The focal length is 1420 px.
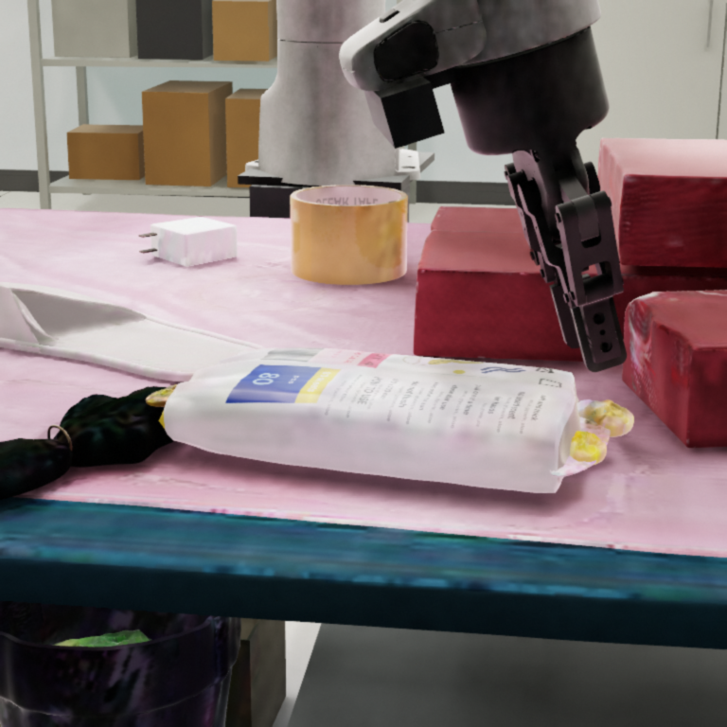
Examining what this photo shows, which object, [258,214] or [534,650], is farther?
[534,650]

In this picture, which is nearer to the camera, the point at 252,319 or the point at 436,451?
the point at 436,451

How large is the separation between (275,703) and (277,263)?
83.9cm

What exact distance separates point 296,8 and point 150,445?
2.643 ft

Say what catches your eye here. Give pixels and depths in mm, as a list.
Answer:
- small white block (180,241): 1086 mm

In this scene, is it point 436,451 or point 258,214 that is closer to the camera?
point 436,451

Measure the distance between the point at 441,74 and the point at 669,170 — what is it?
200mm

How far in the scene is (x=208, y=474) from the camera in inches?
26.72

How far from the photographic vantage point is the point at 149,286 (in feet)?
3.384

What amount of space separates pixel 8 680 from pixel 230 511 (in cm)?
86.4

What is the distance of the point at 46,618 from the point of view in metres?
1.570

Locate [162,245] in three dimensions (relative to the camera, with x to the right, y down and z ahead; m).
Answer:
(-0.157, -0.092, 1.107)

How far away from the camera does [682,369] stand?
71.5 cm

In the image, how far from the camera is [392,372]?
701 millimetres

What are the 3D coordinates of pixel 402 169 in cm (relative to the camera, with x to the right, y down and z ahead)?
(4.1, -20.0, 146.3)

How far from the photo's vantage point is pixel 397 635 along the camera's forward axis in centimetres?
169.5

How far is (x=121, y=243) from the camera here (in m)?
1.169

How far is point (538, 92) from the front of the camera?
0.685 meters
